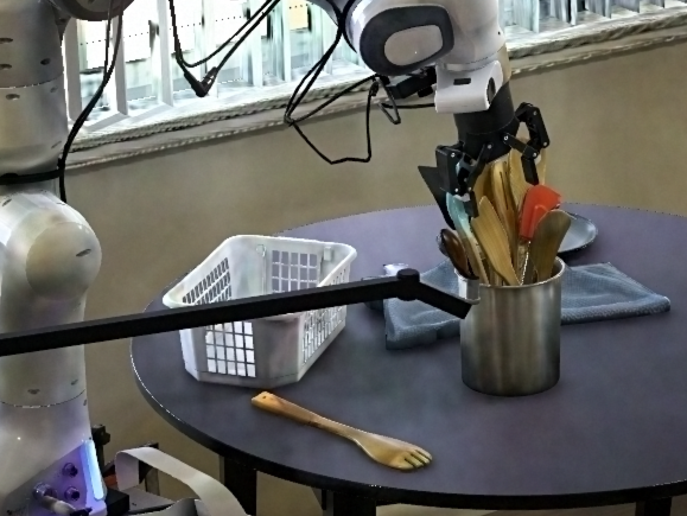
the dark spoon near (x=456, y=250) distance from the spot at pixel (x=534, y=210):
0.15 meters
depth to the spot at pixel (x=552, y=439):
3.32 meters
camera-to-wooden spatula near (x=485, y=230) distance:
3.33 meters
dist the wooden spatula near (x=485, y=230) to the blue grey cloth near (x=589, y=299):
0.44 meters
